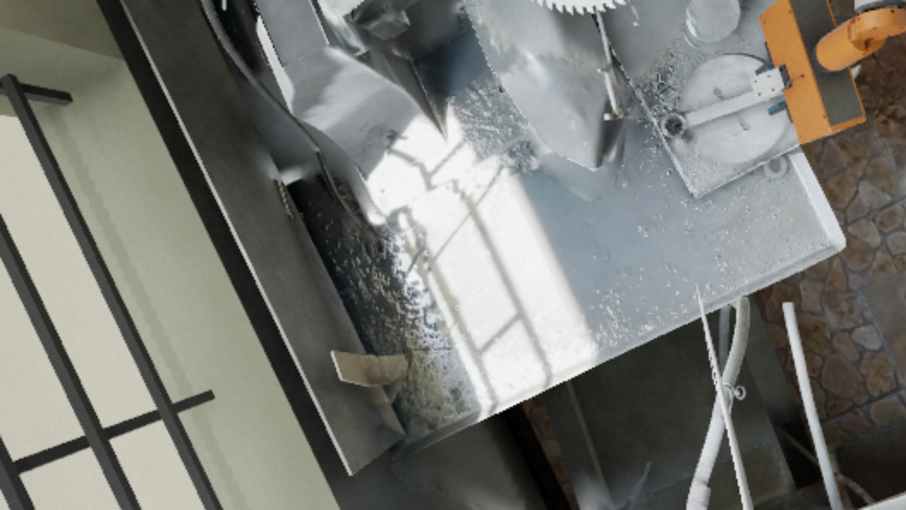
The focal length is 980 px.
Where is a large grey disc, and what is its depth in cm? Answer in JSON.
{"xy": [747, 134], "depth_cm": 125.7}
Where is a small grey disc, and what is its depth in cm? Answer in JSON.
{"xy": [718, 11], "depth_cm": 122.3}
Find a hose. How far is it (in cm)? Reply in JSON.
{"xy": [716, 430], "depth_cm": 101.7}
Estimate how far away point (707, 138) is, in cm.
126.8
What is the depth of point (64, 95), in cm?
117.0
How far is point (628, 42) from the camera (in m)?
1.283
